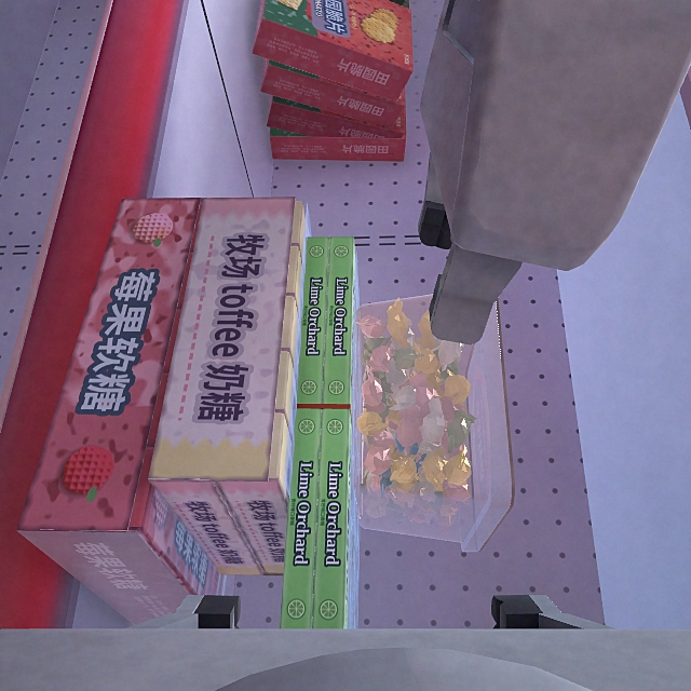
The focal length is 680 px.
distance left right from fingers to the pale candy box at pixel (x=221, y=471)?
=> 4.5 cm to the left
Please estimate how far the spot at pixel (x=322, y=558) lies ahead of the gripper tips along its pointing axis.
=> 2.7 cm
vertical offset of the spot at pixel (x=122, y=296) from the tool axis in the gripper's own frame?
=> 9.8 cm up
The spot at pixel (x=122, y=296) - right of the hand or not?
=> nope
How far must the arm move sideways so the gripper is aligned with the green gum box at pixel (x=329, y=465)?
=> 1.1 cm to the left
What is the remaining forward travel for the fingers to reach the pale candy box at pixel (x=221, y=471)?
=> 2.2 cm
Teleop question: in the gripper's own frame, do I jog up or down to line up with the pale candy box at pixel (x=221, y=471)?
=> up
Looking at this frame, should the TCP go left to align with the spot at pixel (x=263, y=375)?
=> yep
